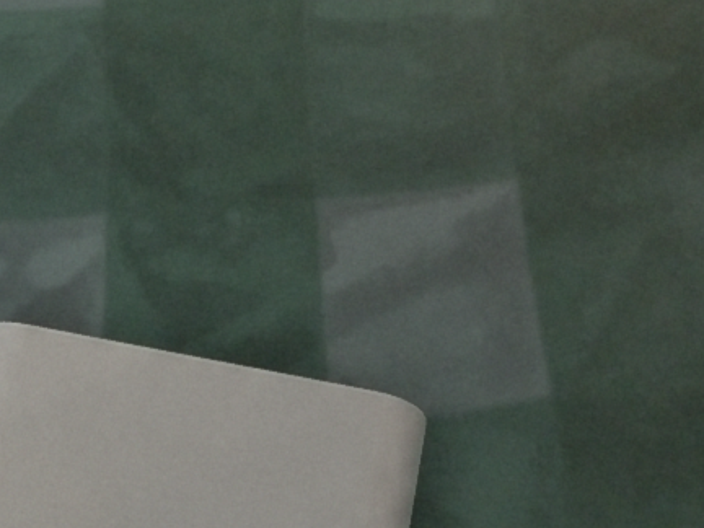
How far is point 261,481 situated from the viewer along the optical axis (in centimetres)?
15.6

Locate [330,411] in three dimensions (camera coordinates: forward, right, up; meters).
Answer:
(0.160, -0.002, -0.016)

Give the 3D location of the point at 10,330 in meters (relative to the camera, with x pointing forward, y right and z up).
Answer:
(0.161, -0.037, -0.007)

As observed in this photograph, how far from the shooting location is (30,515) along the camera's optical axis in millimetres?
152

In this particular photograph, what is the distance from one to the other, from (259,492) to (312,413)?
0.011 m

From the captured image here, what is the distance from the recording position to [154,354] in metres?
0.161

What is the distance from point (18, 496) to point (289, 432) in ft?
0.096

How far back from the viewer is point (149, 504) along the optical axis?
154 millimetres

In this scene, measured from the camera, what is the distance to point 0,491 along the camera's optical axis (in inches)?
6.03

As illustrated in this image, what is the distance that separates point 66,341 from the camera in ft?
0.528

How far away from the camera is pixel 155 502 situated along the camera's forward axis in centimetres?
15.4

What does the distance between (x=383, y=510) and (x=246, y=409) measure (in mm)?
18

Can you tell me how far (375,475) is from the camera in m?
0.157

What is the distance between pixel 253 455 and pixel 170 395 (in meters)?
0.011

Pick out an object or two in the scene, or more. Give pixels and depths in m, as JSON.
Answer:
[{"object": "white charger", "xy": [80, 497], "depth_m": 0.154}]
